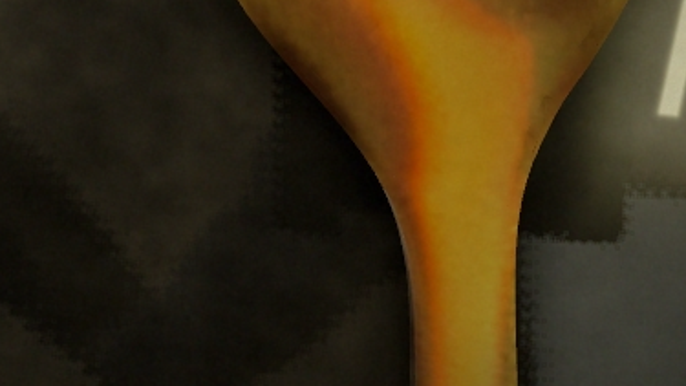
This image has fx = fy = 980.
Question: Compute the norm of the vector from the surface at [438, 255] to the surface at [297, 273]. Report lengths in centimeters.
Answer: ~3 cm

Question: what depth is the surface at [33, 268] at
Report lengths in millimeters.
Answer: ~189 mm

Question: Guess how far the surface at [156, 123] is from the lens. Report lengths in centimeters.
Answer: ~17 cm

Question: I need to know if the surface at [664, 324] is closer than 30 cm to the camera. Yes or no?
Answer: yes

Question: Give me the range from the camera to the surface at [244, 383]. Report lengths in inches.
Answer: ~8 in

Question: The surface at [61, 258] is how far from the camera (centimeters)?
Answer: ~19 cm

